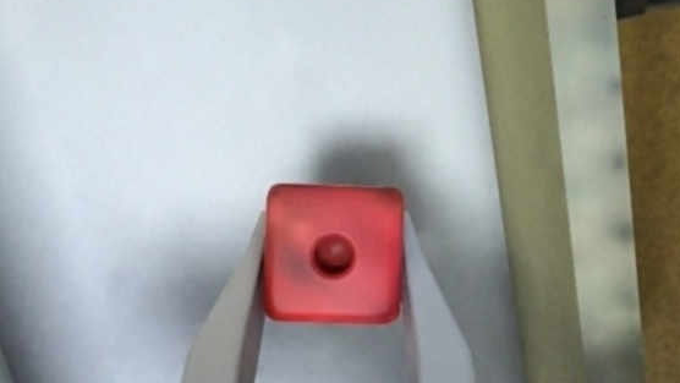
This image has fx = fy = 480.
Seen from the camera, the red block at 318,257 lies at a depth of 5.0 in.
The distance between the lens and point 165,97 is 7.2 in.
Point 667,329 and the red block at 318,257 sit about 12.1 in from each other.
From where the picture was taken, point 667,329 is about 12.6 in away.
The direct distance between point 587,142 and point 493,244 works out to 3.1 in.
The depth offset of point 40,96 relative to point 587,142 is 2.4 in.
In camera coordinates, point 206,215 has a depth of 7.6 in.
